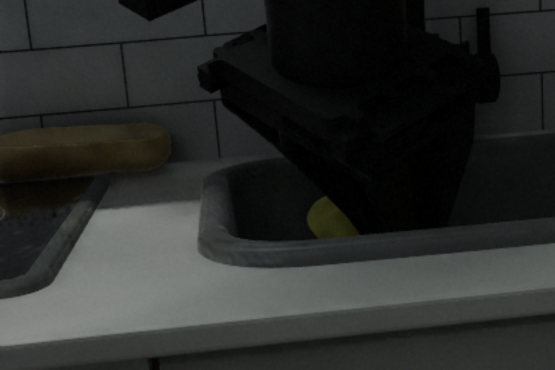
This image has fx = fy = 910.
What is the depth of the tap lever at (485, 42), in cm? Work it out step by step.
Actual size ≈ 5.4 cm
Edges: (484, 6), (489, 102)
Size in pixels = √((489 - 484)² + (102 - 6)²) = 96 px
Distance from the camera = focal length · actual size / size in pixels = 910 · 5.4 / 96 = 51.2 cm
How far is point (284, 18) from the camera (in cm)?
34.8
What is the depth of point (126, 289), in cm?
30.6
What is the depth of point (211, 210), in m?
0.38
